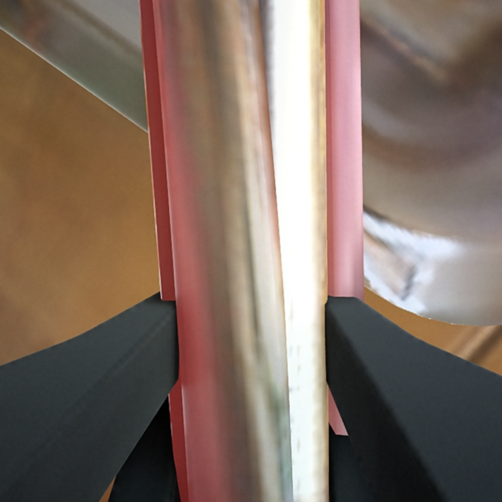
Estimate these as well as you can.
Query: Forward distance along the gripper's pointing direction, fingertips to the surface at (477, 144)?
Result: 8.4 centimetres.
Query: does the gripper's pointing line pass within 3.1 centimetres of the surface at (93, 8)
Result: Nope.
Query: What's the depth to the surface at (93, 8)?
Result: 15.0 centimetres.
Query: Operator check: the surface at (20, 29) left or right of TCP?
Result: Left.
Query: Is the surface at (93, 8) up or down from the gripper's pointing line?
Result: Up.
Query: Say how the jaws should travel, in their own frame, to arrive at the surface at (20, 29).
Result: Left 4.5 centimetres, up 3.0 centimetres, forward 5.3 centimetres.
